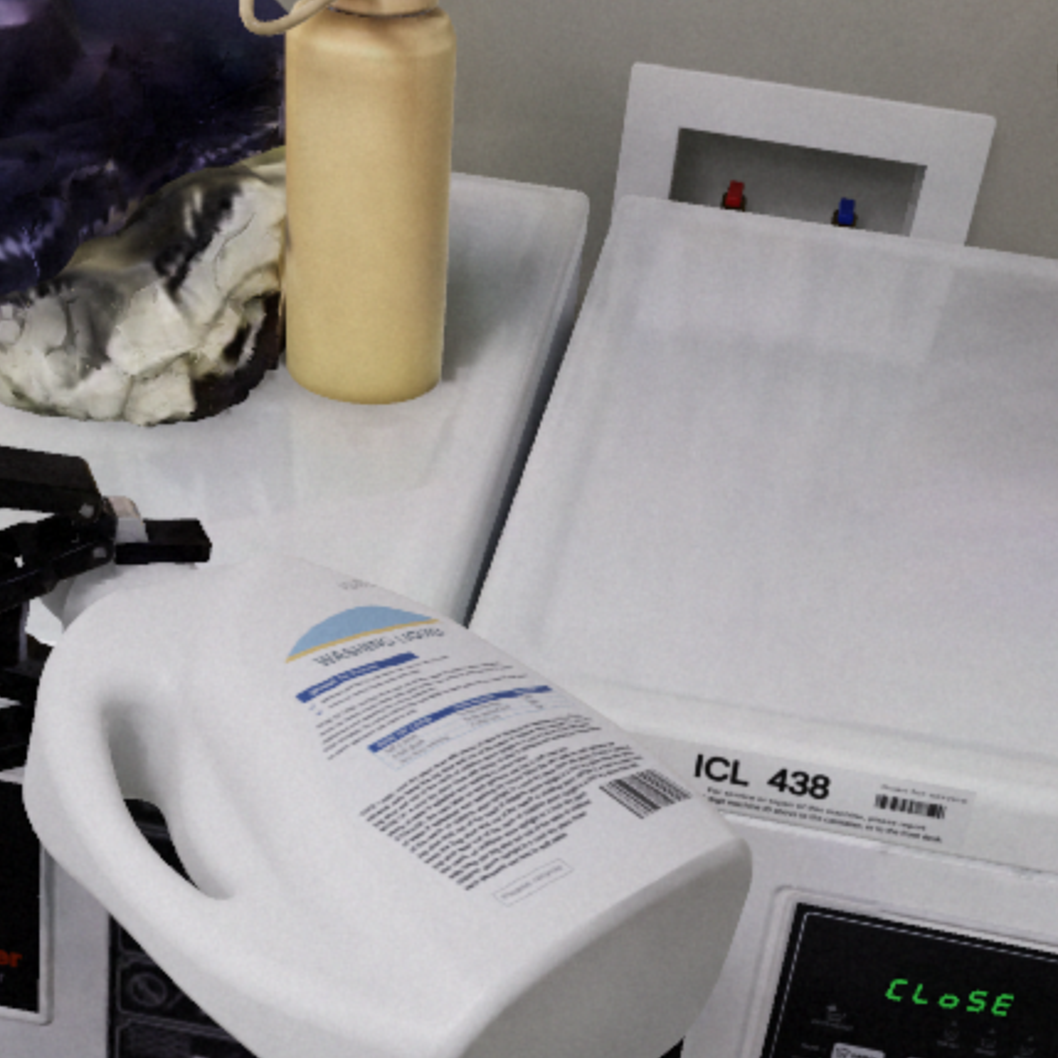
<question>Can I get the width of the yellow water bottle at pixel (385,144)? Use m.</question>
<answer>about 0.087 meters</answer>
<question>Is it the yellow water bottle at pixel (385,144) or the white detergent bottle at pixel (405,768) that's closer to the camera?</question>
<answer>the white detergent bottle</answer>
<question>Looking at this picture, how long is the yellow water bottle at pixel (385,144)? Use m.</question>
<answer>about 0.207 meters</answer>
